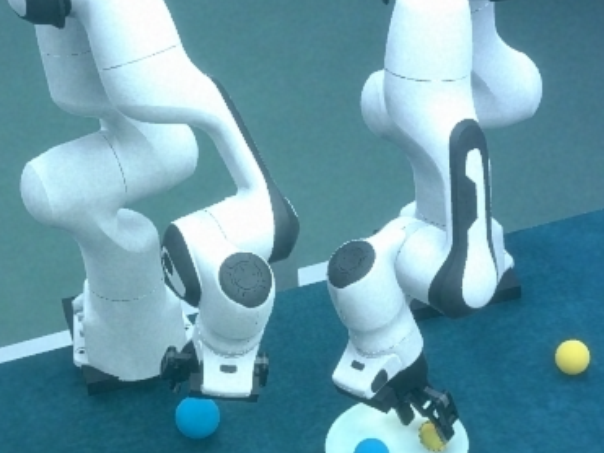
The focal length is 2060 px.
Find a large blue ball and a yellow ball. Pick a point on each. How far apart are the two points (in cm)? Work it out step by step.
Large blue ball: at (205, 422), depth ~ 290.7 cm
Yellow ball: at (573, 357), depth ~ 294.9 cm
Gap across the image ~ 53.3 cm
Depth gap = 294.9 - 290.7 = 4.2 cm
Total distance = sqrt(gap across the image**2 + depth gap**2) = sqrt(53.3**2 + 4.2**2) = 53.5 cm
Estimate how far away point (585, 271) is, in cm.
315.7
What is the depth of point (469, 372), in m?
3.00
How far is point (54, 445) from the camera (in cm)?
295.8
